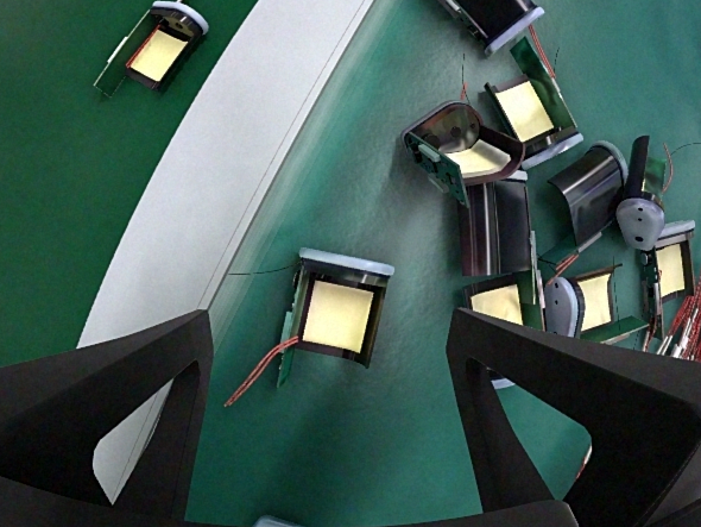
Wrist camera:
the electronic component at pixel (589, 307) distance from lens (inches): 6.7
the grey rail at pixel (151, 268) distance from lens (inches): 6.2
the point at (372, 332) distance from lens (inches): 6.2
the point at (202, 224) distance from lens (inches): 6.3
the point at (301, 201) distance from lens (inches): 6.4
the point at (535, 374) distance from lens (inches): 2.6
